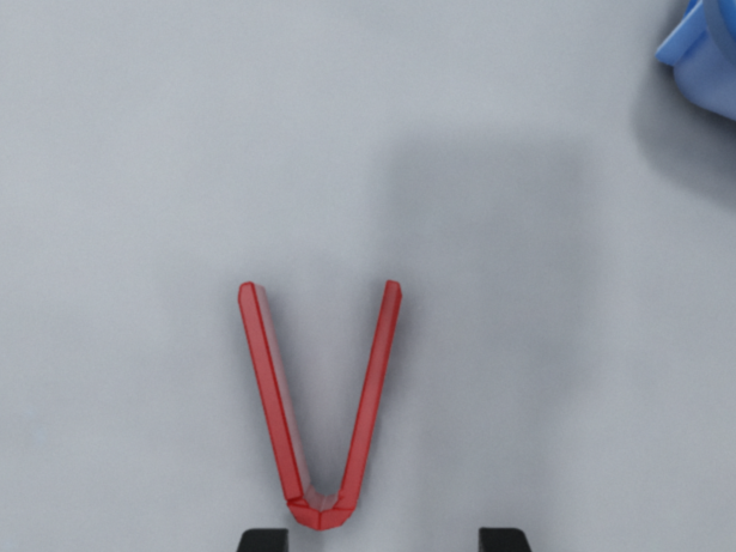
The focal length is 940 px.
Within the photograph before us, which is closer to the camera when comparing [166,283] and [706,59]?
[706,59]

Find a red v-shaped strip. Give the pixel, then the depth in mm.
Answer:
[257,309], 191 mm

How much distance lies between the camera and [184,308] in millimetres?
210

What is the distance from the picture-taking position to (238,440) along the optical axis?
20.8cm

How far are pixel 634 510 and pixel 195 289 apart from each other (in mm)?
108

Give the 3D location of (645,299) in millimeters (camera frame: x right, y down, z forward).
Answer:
(61, 5, 208)

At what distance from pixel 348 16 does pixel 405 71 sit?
18mm

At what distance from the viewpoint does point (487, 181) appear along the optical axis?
210mm

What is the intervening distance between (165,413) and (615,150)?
116mm

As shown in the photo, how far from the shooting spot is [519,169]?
0.21 m

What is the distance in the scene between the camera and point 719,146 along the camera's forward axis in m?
0.21

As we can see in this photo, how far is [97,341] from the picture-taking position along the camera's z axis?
210 millimetres

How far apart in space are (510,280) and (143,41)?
0.10 metres

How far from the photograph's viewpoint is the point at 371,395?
0.19m

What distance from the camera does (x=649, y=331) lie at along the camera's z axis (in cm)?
20.8

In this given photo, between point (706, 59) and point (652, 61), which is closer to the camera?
point (706, 59)

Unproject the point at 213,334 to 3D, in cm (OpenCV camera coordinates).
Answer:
(-3.4, 1.3, 20.9)
